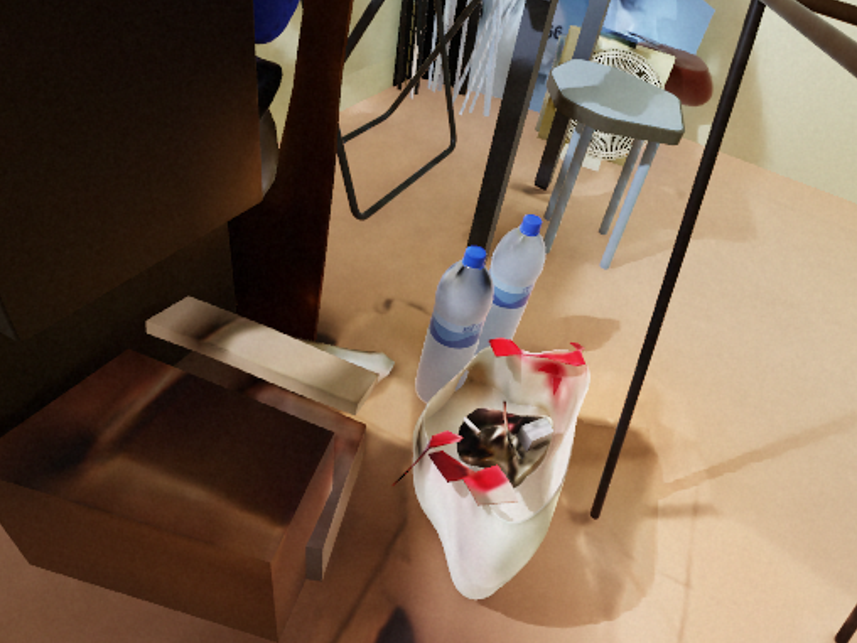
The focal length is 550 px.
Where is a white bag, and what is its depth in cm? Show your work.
Location: (510, 437)
Edges: (448, 563), (530, 352)
Size in the image = √((530 − 448)² + (563 − 352)²) = 226 px
Actual size ≈ 30.1 cm
Distance = focal length × actual size ÷ size in the image = 550 × 30.1 ÷ 226 = 73.3 cm
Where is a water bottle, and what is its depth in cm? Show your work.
Location: (459, 292)
Edges: (430, 317), (480, 334)
Size in the image = √((480 − 430)² + (334 − 317)²) = 53 px
Actual size ≈ 8.0 cm
Distance = focal length × actual size ÷ size in the image = 550 × 8.0 ÷ 53 = 83.0 cm
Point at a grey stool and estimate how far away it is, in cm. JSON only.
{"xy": [625, 108], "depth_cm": 112.2}
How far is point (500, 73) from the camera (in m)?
2.020
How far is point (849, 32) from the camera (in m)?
1.816
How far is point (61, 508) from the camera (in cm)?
52.8
